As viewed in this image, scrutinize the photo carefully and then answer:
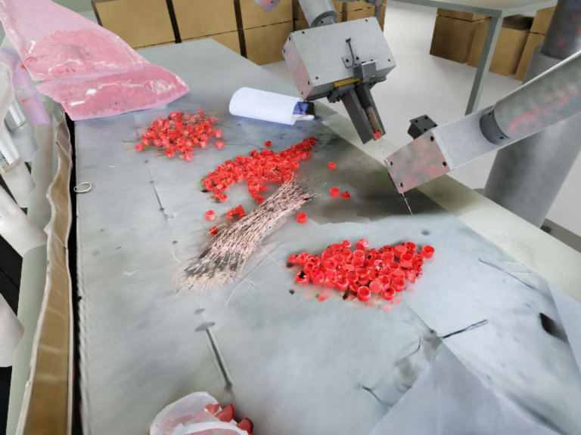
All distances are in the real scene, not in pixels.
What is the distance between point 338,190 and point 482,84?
5.587 ft

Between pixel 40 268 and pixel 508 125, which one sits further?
pixel 40 268

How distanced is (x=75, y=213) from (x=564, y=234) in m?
1.302

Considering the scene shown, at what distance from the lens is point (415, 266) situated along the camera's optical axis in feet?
1.407

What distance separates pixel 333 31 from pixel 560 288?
0.440 meters

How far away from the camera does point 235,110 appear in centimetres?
79.3

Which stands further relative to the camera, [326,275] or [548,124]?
[326,275]

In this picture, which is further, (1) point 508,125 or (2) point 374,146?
(2) point 374,146

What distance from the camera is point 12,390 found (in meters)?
0.404

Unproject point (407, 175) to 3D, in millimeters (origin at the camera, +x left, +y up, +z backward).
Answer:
(-126, 45, -378)

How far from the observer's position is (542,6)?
168.1 centimetres

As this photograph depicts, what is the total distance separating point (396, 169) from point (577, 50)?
545 mm

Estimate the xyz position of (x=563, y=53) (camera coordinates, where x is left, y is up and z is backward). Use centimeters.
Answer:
(-51.6, 30.9, -66.0)

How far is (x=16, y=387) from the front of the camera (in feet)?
1.323

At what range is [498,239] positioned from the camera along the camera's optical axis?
0.467 meters

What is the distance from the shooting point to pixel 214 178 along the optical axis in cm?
60.8

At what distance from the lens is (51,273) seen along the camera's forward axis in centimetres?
40.7
